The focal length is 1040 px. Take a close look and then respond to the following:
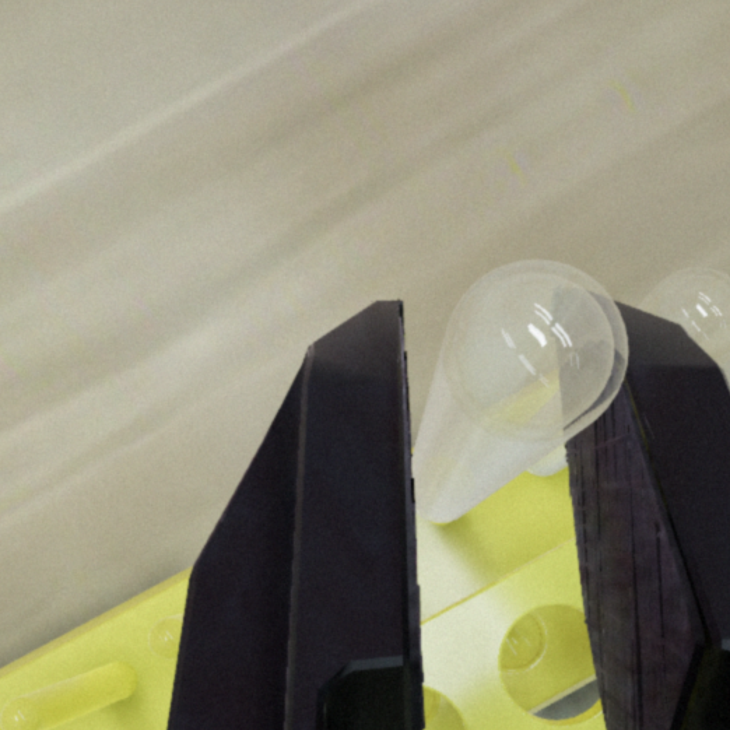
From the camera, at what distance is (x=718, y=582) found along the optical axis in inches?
2.34

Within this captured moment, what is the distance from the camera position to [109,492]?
29.2cm

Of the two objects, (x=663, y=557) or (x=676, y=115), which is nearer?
(x=663, y=557)

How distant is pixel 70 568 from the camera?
289 mm

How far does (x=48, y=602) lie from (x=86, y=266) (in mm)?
97

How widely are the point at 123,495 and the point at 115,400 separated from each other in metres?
0.03

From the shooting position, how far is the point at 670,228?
30.3 cm

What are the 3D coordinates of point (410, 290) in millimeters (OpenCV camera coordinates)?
(13, -22, 302)

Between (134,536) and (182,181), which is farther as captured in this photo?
(182,181)

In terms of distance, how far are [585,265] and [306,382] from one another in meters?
0.24

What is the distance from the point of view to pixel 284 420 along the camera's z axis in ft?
0.27

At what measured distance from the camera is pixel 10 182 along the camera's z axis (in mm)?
312

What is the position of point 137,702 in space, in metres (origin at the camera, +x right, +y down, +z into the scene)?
(-0.059, 0.087, 0.266)

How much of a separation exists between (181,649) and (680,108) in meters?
0.28

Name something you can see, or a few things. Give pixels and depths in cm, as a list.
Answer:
- clear test tube (529, 357): 7.1 cm

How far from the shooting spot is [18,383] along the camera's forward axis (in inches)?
11.79

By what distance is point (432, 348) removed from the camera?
29.8cm

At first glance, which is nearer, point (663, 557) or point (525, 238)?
point (663, 557)
